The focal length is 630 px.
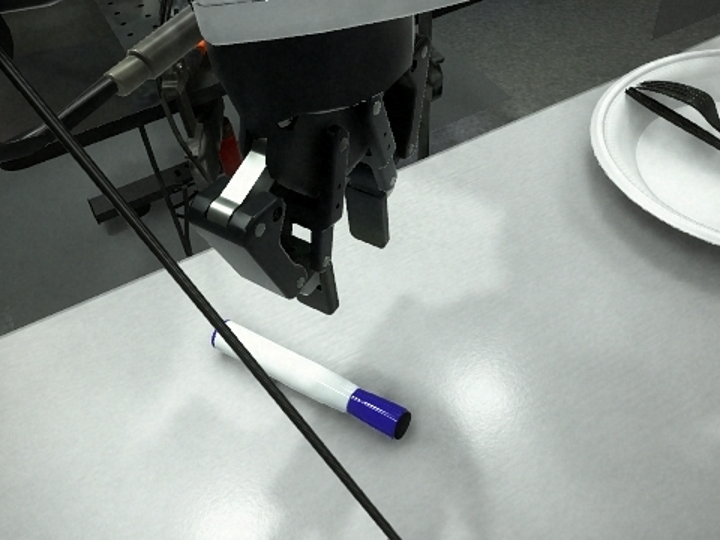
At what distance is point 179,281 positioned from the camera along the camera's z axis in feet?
0.327

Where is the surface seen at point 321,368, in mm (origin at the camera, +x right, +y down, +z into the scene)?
(-22, 56, 360)

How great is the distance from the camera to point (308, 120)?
22.7cm

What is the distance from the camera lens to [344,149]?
0.799ft

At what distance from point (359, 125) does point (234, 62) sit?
0.070 metres

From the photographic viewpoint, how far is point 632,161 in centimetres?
45.8

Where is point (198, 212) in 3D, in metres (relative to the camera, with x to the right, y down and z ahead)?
(-0.056, -0.020, 0.223)

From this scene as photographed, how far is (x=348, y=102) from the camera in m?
0.210

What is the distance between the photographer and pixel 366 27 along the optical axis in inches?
7.65

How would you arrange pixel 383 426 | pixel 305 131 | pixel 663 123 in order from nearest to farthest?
pixel 305 131 < pixel 383 426 < pixel 663 123

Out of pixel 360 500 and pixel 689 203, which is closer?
pixel 360 500

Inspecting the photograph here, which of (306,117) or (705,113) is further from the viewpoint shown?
(705,113)

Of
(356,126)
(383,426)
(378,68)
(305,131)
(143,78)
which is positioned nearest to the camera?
(143,78)

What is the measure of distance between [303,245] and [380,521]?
0.188 metres

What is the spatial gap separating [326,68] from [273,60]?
1.6cm

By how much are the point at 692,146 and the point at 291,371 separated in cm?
34.3

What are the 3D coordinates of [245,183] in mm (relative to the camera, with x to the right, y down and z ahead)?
(-41, -30, 225)

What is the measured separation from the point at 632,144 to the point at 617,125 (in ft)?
0.064

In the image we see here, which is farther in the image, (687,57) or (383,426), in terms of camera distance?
(687,57)

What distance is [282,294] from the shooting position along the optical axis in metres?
0.259

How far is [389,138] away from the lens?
0.276 m

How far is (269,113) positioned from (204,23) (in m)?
0.084

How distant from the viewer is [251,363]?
3.89 inches
